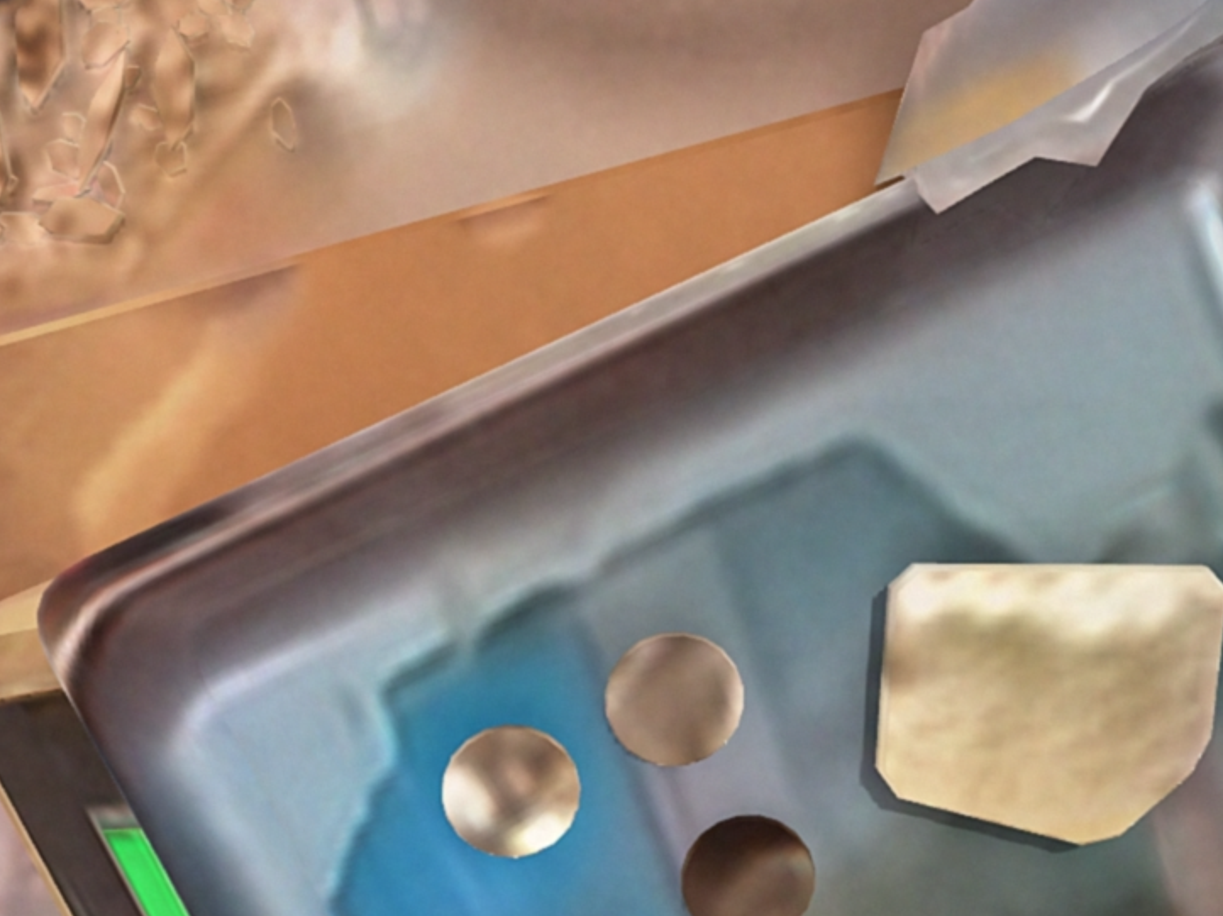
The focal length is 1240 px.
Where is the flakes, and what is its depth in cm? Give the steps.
Location: (171, 117)
Endpoints: (174, 25), (174, 148)
Size in the image = 148 − 25 = 123 px
Physical size ≈ 3.3 cm
Distance = focal length × physical size / size in the image = 1240 × 3.3 / 123 = 33.3 cm
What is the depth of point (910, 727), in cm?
21.7
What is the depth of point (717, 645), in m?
0.221
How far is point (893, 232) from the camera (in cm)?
20.5
